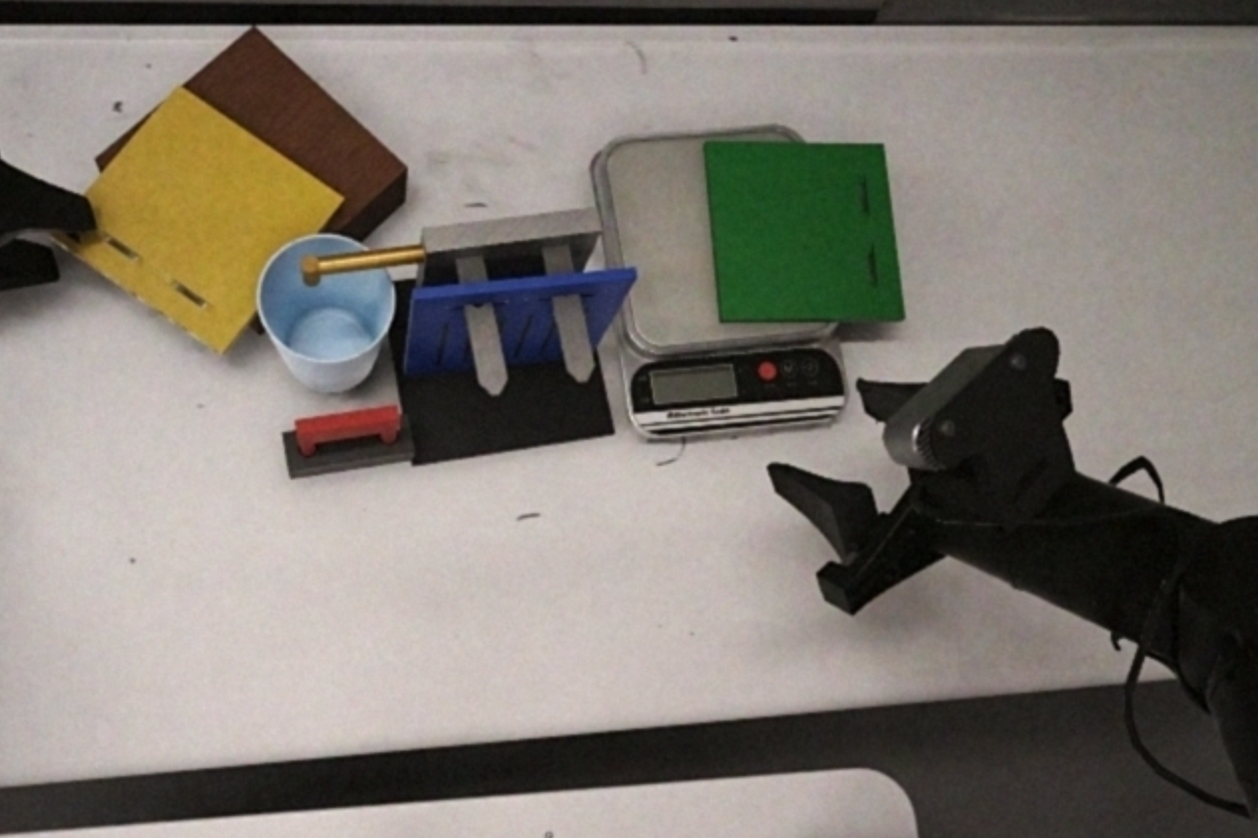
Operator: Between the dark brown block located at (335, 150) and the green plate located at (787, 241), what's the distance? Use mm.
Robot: roughly 285mm
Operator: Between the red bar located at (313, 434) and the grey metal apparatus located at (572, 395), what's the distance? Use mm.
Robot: roughly 173mm
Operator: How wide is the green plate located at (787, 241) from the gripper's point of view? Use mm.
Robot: roughly 122mm
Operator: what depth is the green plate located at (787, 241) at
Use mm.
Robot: roughly 699mm
